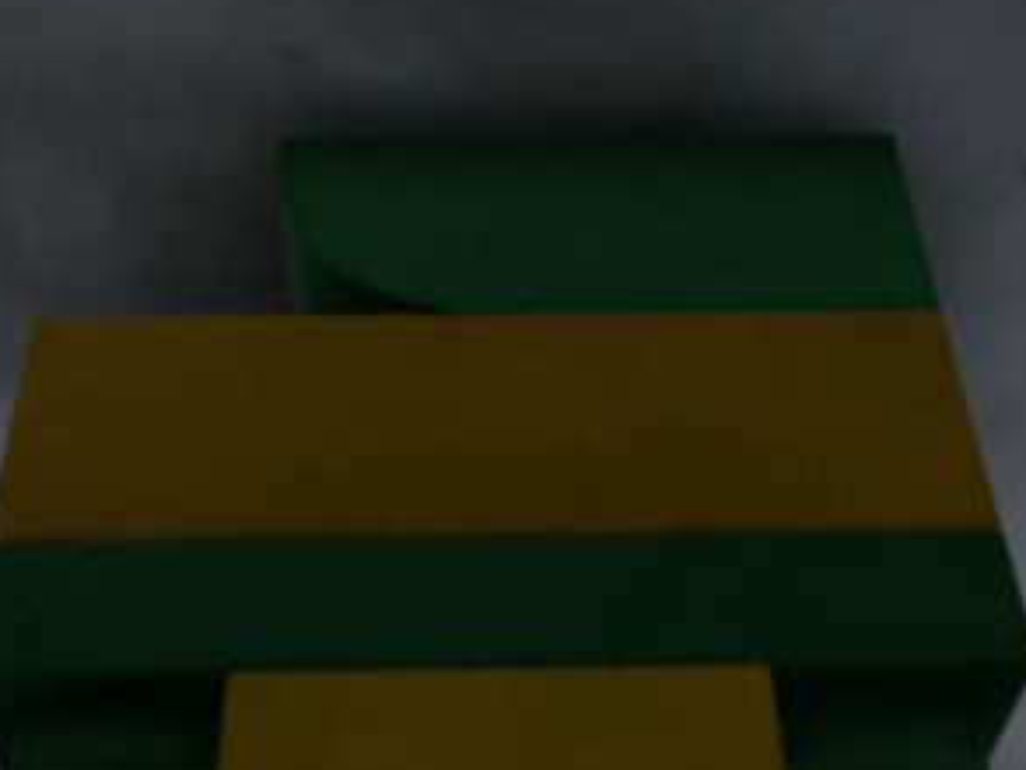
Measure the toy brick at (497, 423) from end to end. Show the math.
Real size ≈ 6.4 cm
Edges: (7, 429), (973, 419)
Size in pixels = √((973 − 7)² + (429 − 419)²) = 966 px
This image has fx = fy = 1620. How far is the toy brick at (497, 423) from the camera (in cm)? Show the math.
Distance from the camera = focal length × real size ÷ size in pixels = 1620 × 6.4 ÷ 966 = 10.7 cm
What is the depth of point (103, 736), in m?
0.095
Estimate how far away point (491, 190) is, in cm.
12.2
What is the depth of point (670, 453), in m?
0.106
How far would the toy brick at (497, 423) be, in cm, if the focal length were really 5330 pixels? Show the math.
Distance from the camera = focal length × real size ÷ size in pixels = 5330 × 6.4 ÷ 966 = 35.3 cm
